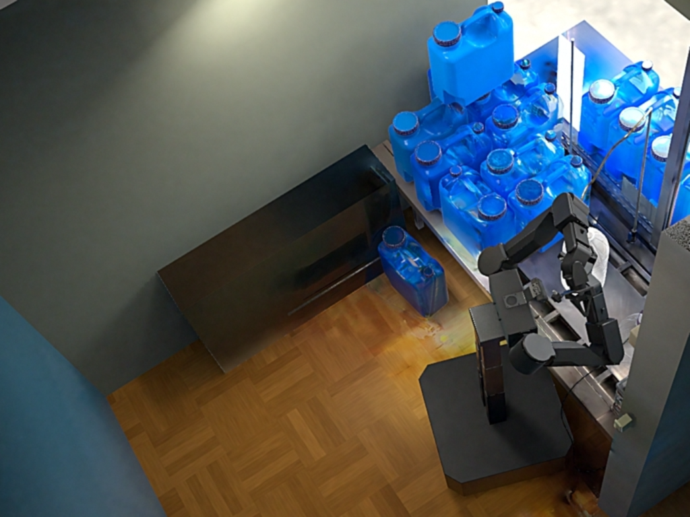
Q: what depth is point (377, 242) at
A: 16.0ft.
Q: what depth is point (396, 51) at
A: 14.1ft.
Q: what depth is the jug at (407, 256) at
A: 15.6ft.
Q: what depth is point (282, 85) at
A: 13.3ft.
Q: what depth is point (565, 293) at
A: 10.7ft.
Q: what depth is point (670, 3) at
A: 10.0ft.
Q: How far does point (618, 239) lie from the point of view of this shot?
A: 13.9ft.
